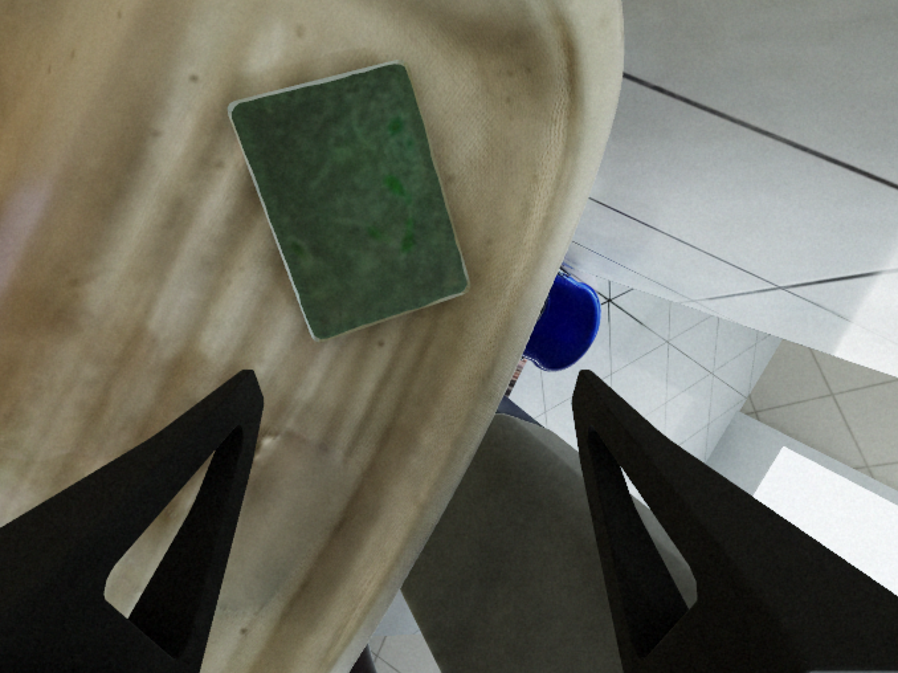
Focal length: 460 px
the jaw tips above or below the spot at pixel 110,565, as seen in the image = above
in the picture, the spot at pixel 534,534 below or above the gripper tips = below
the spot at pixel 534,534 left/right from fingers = right 67 millimeters
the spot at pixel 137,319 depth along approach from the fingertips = 75 millimeters
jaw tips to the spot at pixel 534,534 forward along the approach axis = 49 millimeters
